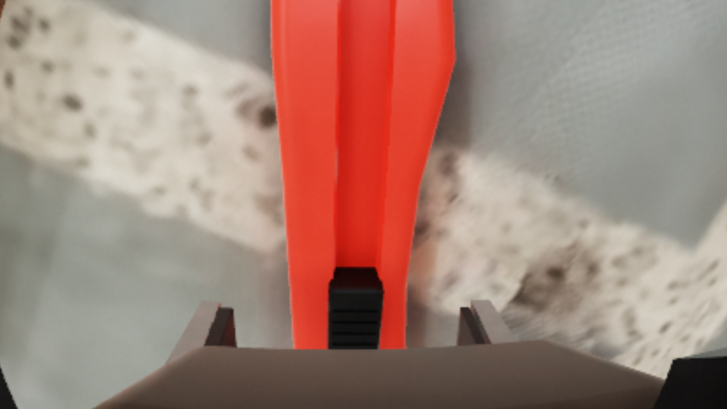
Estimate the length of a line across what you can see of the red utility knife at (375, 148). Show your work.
Actual size ≈ 3.0 cm
Edge pixels: (279, 148), (429, 148)
Apparent size = 429 - 279 = 150 px
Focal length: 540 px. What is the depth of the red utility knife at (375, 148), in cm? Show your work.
Distance from the camera = focal length × actual size / apparent size = 540 × 3.0 / 150 = 10.8 cm
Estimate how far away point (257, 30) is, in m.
0.113
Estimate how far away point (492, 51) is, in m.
0.114
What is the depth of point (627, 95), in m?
0.118
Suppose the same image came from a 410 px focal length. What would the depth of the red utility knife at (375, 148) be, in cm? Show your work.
Distance from the camera = focal length × actual size / apparent size = 410 × 3.0 / 150 = 8.2 cm
